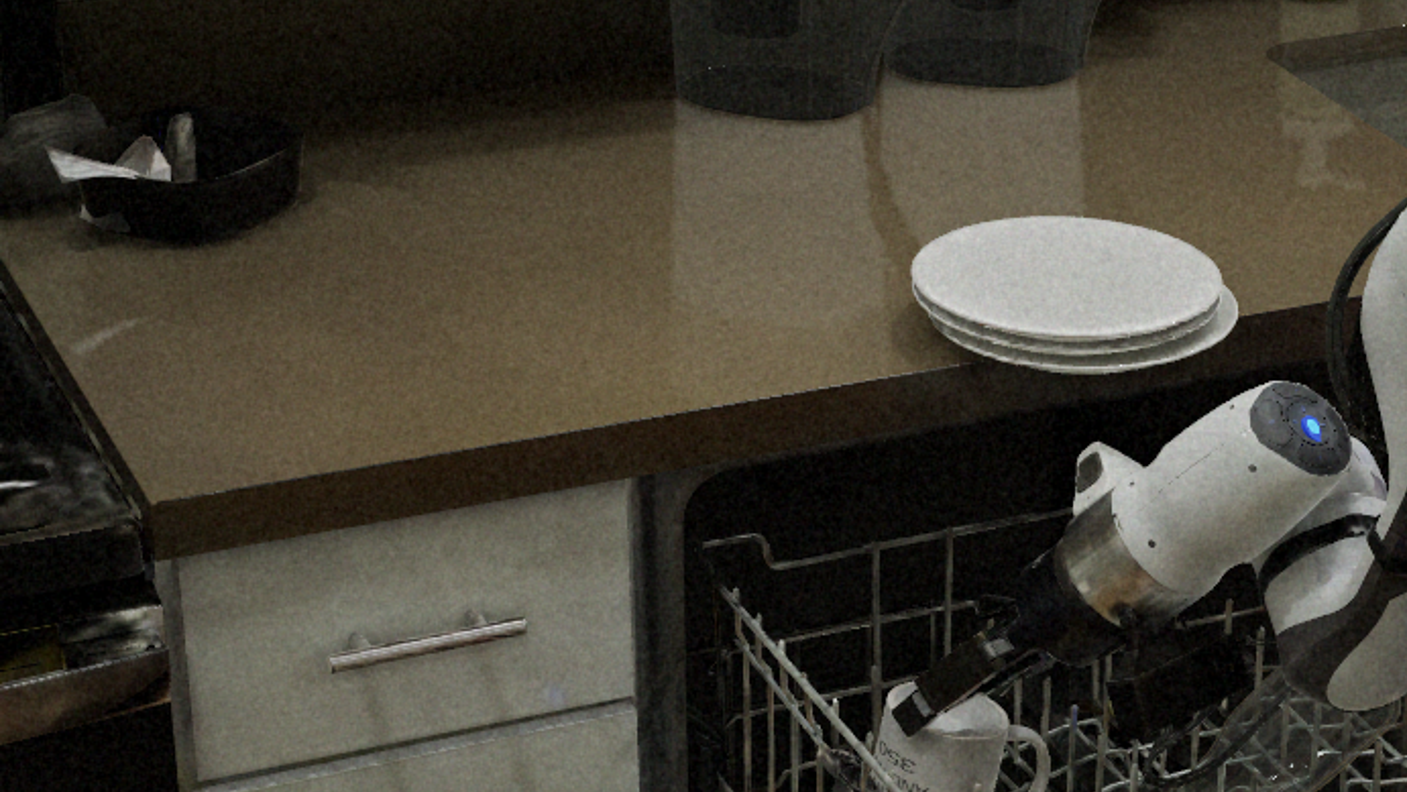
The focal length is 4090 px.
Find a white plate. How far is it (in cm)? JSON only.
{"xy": [1025, 261], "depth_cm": 270.6}
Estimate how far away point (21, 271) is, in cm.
279.2
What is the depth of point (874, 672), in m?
2.75
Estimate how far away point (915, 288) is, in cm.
266.2
